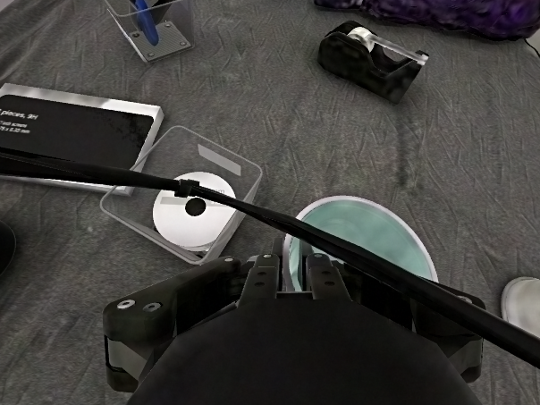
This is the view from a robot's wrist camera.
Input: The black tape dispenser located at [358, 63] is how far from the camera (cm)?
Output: Approximately 37.2cm
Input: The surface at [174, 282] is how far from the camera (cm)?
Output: Approximately 11.3cm
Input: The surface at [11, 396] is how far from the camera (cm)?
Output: Approximately 24.7cm
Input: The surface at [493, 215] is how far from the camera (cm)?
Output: Approximately 33.0cm
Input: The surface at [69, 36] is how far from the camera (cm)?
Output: Approximately 42.2cm
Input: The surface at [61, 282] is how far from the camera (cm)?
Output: Approximately 28.3cm
